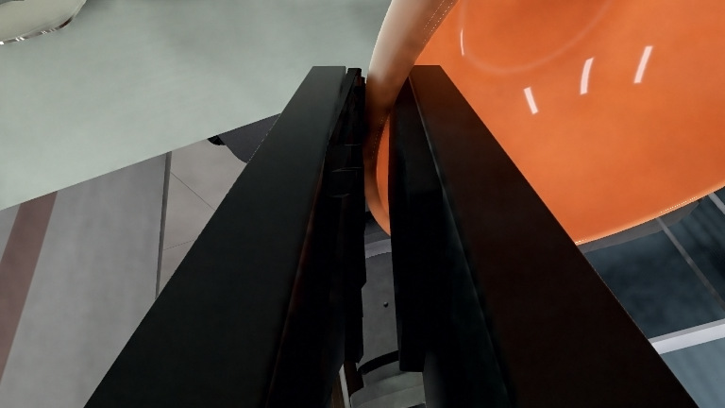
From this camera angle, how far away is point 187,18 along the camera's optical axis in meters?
0.17

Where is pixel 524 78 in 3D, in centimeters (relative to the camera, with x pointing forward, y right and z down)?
(12.3, 5.1, -4.0)

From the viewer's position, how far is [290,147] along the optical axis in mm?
42

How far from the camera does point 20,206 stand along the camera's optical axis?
1.882 ft

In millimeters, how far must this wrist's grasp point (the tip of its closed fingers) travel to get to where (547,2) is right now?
67

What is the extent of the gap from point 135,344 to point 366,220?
38.1 cm

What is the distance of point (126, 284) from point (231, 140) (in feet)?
1.10

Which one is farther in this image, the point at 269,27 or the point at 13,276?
the point at 13,276

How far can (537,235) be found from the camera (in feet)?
0.09

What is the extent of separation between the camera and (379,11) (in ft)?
0.60

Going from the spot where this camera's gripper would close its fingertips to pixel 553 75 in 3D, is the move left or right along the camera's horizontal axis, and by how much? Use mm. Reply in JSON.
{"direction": "right", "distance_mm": 58}

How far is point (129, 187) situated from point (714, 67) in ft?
3.05

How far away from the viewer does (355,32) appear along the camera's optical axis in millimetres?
190

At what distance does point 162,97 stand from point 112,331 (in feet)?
2.05

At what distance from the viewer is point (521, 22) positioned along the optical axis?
0.11m

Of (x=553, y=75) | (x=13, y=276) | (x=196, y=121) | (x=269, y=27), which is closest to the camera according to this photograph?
(x=553, y=75)

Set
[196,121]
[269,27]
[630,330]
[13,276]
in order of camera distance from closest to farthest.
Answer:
1. [630,330]
2. [269,27]
3. [196,121]
4. [13,276]

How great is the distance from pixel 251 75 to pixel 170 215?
55.90 inches

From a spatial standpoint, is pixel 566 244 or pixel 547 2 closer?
pixel 566 244

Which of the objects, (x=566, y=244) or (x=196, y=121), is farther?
(x=196, y=121)

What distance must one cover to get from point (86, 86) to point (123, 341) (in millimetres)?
646

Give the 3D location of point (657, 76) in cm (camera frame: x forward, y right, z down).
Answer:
(11.4, 8.6, -3.7)

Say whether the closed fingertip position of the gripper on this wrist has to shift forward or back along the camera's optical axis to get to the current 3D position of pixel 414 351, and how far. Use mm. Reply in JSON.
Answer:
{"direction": "back", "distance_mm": 34}

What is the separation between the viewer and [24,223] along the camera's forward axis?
58.2 cm

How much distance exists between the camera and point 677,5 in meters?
0.10

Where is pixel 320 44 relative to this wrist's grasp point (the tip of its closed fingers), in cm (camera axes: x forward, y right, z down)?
(11.0, -2.3, -6.4)

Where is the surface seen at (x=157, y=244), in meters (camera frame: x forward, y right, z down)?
(0.848, -0.448, 0.088)
